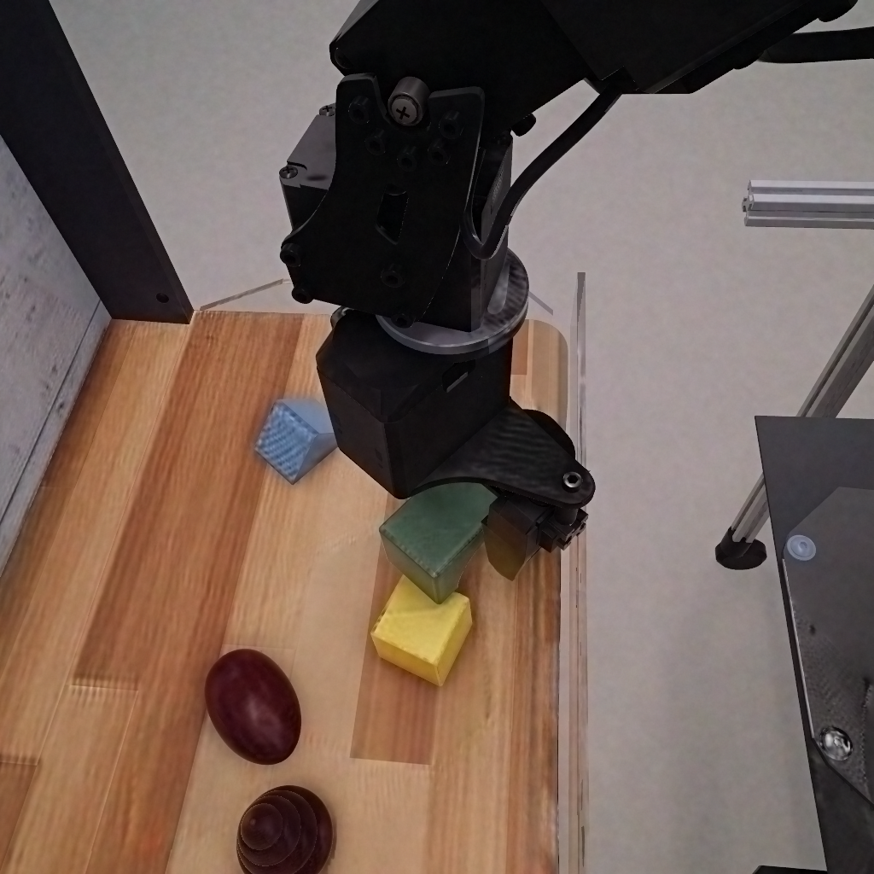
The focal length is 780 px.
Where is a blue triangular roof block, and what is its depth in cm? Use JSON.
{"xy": [300, 447], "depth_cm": 35.7}
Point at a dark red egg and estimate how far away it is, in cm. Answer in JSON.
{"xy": [269, 720], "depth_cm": 29.2}
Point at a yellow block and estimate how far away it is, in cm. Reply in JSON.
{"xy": [410, 615], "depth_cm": 29.5}
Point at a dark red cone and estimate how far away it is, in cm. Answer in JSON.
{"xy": [294, 823], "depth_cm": 25.3}
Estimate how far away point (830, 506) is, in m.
0.311
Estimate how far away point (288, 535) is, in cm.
34.8
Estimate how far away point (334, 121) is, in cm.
17.2
